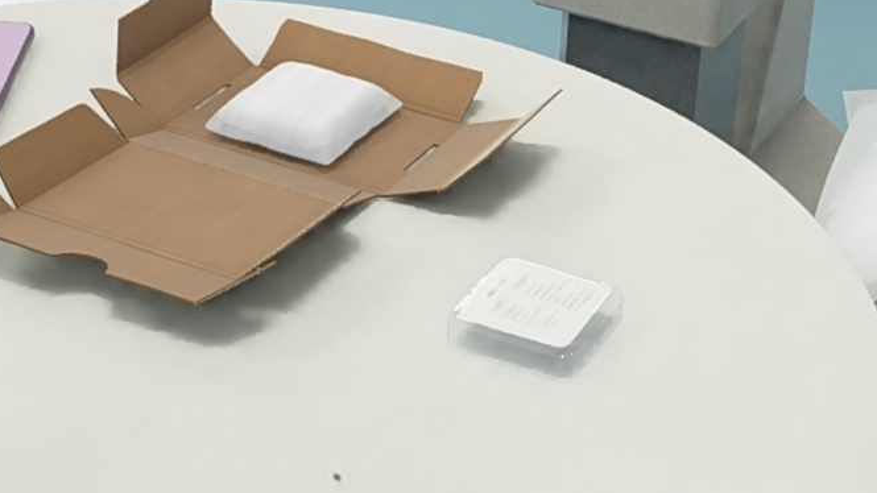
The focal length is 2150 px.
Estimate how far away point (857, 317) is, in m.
1.160
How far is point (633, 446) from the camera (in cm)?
104.0
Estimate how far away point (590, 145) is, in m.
1.309
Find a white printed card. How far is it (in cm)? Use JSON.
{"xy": [533, 313], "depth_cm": 110.1}
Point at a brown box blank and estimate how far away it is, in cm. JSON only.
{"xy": [125, 186], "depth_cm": 118.9}
